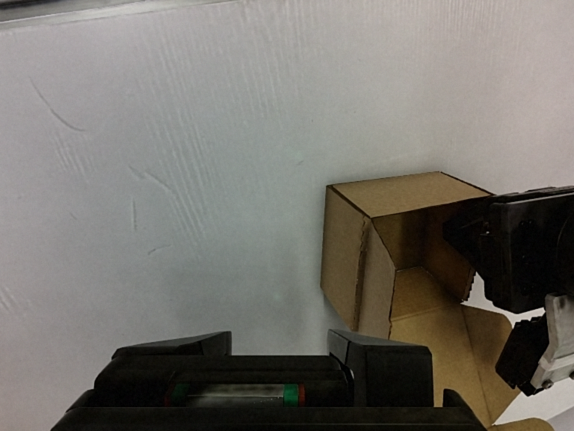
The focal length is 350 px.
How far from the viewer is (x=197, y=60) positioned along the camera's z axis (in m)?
0.215

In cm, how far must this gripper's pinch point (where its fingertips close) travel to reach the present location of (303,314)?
15.2

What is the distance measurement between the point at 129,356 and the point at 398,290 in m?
0.261

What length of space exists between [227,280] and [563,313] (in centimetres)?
22.7

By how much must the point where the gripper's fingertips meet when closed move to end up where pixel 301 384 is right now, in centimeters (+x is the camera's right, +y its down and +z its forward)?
(0.8, -2.2, -9.1)

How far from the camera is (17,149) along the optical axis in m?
0.203

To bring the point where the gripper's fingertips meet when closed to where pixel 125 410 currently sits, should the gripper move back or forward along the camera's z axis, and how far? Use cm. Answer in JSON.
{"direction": "back", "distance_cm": 9.9}

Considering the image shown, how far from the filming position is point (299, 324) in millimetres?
333

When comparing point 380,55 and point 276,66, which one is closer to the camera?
point 276,66

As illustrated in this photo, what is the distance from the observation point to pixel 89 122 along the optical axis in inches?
8.25

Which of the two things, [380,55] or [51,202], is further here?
[380,55]

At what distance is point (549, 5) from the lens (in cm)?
28.1

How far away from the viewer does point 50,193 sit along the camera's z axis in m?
0.218

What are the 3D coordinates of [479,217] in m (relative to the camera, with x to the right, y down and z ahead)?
(0.137, 0.001, 0.247)

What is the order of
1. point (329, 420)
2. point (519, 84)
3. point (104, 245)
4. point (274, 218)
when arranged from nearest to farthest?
point (329, 420) → point (104, 245) → point (274, 218) → point (519, 84)

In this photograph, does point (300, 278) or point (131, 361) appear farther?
point (300, 278)

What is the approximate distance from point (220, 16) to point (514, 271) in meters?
0.228

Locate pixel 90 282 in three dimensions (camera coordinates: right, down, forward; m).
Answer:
(-0.142, 0.048, 0.250)

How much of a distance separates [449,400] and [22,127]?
9.60 inches

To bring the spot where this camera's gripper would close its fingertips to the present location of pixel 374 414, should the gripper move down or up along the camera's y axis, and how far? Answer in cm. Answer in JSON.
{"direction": "up", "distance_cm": 2.1}

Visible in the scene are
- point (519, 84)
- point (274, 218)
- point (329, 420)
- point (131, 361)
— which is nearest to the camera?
point (329, 420)

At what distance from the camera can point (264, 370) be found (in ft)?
0.315

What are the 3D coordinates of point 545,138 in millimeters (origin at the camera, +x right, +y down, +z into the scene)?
(253, -76, 340)

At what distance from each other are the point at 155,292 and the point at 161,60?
0.167 m

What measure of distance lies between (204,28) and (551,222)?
0.234 metres

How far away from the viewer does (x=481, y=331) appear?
301 mm

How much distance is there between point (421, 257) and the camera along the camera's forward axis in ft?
1.142
